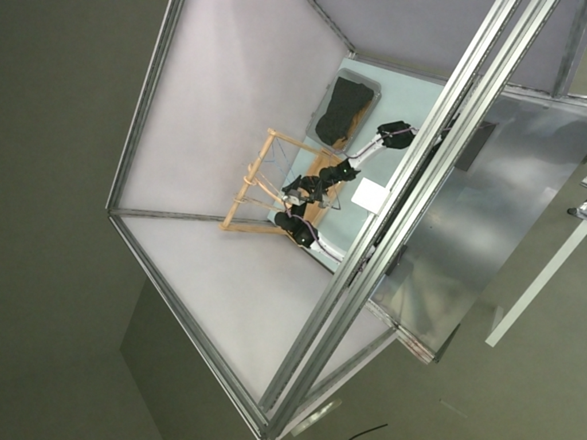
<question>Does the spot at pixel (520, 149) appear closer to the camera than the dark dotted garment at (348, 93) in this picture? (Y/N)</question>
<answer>Y</answer>
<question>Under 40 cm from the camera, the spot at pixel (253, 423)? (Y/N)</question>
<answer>N</answer>
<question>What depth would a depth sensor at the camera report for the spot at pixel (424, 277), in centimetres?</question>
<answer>143</answer>
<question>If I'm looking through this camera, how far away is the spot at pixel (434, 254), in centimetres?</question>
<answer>141</answer>
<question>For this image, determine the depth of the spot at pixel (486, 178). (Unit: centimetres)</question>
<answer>131</answer>
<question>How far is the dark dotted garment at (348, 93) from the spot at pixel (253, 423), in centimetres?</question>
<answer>157</answer>
